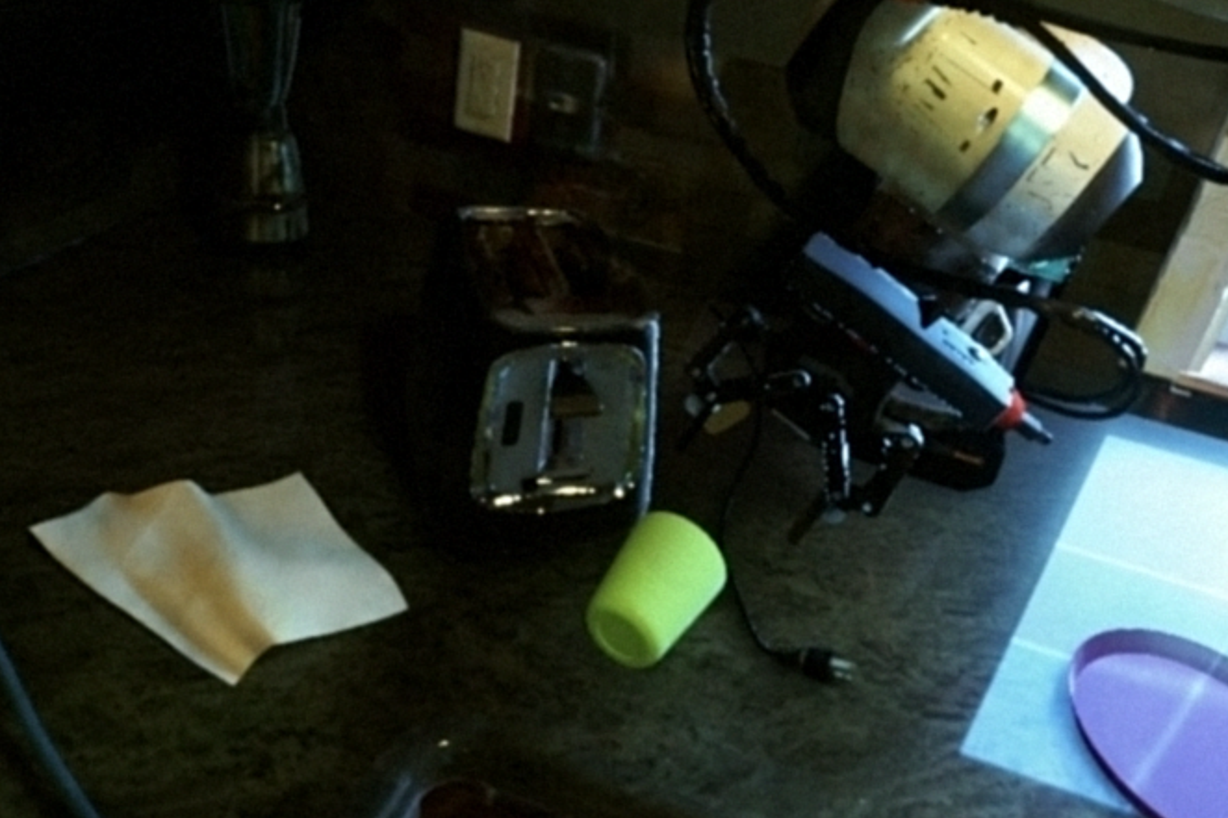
The 3D distance between the blender near x=242, y=193 and the yellow-green cup near x=665, y=577 comes to 26.4 in.
The creased white sheet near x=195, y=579 is at a depth of 24.6 in.
Physically, the yellow-green cup near x=665, y=577 is about 4.0 in in length.
The physical width of the yellow-green cup near x=665, y=577 comes out to 2.6 in.
